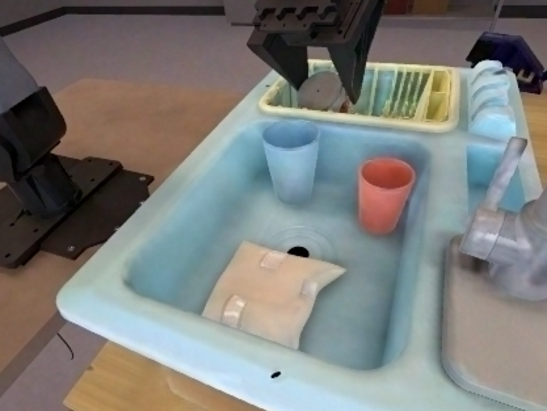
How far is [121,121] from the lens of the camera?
0.625 meters

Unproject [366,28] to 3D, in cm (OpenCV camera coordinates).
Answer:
(7.8, -14.9, 28.3)

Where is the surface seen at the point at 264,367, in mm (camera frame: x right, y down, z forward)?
(-4, 74, 150)

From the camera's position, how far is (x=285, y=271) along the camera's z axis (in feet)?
0.773

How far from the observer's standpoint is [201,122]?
59.5 cm

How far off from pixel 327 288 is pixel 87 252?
0.292 m

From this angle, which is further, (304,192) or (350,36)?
(304,192)

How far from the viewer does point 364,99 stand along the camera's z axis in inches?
16.18

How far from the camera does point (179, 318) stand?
171 mm

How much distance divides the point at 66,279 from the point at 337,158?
316mm

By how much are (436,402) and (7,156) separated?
414 millimetres

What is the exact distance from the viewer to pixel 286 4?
10.13 inches

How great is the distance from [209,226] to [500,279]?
20.5 centimetres

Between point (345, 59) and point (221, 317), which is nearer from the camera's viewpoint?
point (221, 317)

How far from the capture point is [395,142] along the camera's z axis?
28.7 centimetres

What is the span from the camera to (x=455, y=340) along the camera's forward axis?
0.145m

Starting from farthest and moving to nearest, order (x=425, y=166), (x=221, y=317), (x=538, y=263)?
(x=425, y=166) > (x=221, y=317) > (x=538, y=263)
